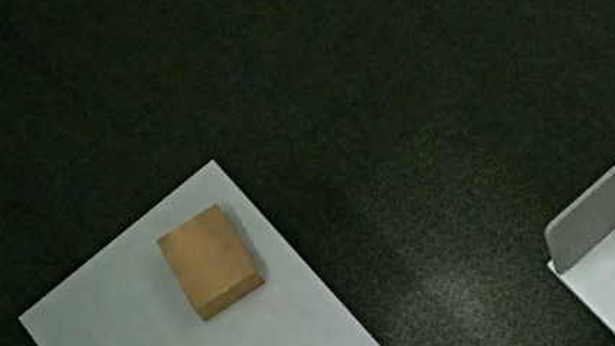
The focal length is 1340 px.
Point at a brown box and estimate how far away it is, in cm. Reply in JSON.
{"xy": [195, 260], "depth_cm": 376.7}
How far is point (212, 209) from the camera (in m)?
3.837
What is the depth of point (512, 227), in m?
4.553
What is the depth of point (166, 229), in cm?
393.6
